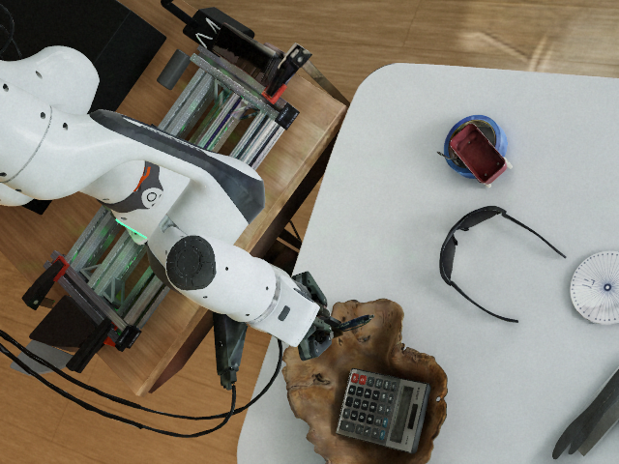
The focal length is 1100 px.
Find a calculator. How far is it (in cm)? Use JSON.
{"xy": [393, 405], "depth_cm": 159.6}
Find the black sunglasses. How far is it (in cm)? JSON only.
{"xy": [488, 213], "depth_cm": 163.9}
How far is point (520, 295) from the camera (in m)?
1.58
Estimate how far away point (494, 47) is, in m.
2.63
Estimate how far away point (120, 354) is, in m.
1.93
